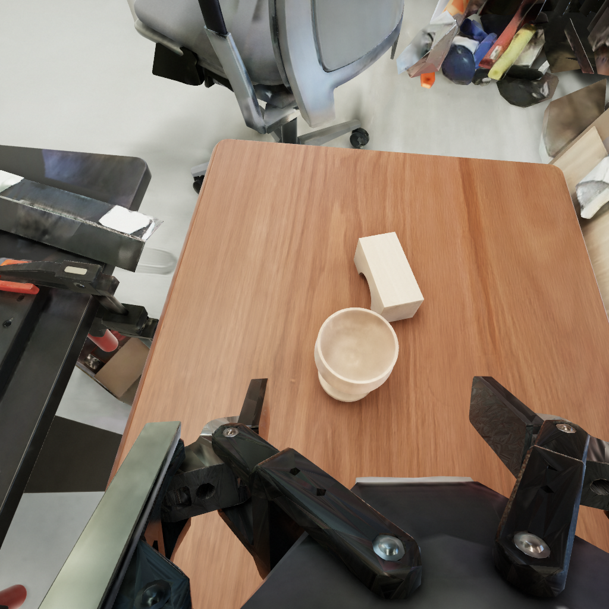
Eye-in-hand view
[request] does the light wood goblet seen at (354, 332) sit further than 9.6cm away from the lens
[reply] Yes
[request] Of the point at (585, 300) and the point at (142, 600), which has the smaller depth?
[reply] Going with the point at (142, 600).
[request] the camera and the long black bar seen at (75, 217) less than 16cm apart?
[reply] No
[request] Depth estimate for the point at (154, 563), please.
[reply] 6.7cm from the camera.
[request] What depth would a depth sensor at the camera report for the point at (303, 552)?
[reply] 7.3cm or so.
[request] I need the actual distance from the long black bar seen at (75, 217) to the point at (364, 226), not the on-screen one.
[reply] Just about 27.6cm.
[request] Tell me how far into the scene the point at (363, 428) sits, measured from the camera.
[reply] That's 24.2cm.
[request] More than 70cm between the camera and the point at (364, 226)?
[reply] No
